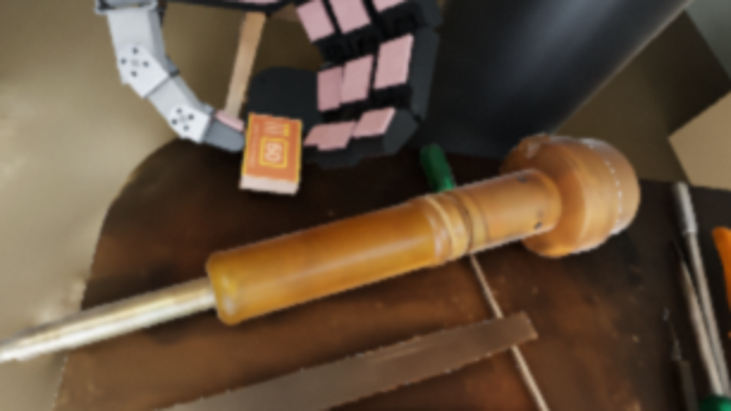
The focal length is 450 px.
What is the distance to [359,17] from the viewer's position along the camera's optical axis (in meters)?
0.296

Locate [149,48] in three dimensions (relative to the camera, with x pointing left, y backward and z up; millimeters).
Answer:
(142, -255, 99)

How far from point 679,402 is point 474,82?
275 mm

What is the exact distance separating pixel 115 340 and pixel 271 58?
1.362m

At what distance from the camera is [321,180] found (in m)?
0.353

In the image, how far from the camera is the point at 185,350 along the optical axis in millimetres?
255

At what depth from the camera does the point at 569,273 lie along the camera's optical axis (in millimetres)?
384

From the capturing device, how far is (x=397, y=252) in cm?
28.7

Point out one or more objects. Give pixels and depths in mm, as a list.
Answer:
- orange matchbox [278,166]: 307 mm

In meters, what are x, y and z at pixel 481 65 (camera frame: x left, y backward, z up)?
(-0.085, -0.414, 0.122)

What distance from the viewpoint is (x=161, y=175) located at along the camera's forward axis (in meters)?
0.307

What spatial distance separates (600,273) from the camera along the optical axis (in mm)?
393

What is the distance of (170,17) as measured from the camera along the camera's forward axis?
1.412 m
